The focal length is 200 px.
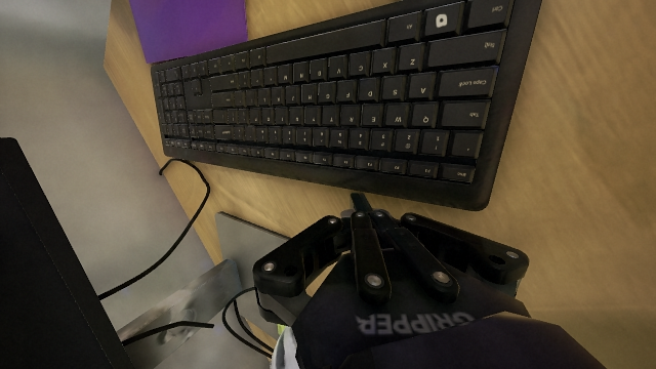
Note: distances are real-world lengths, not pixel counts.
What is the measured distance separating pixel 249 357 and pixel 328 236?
489 mm

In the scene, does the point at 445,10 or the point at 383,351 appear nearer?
the point at 383,351

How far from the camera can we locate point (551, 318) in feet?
0.513

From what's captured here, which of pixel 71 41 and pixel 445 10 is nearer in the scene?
pixel 445 10

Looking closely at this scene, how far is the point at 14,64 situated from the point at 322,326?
65.2cm

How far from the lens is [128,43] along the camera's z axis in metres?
0.346

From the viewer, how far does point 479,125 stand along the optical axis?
0.409ft

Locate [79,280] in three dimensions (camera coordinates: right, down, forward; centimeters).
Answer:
(-18.4, 7.1, 14.6)

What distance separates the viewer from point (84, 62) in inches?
16.12

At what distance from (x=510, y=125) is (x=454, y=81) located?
0.174 ft

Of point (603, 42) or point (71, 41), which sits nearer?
point (603, 42)

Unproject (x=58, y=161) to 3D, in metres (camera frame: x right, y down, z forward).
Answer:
(-0.453, -0.039, 0.331)

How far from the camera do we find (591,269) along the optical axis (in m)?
0.137

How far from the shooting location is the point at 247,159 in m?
0.240

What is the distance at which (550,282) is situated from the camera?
150mm

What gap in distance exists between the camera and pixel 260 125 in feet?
0.734

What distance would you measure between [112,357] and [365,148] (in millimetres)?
277
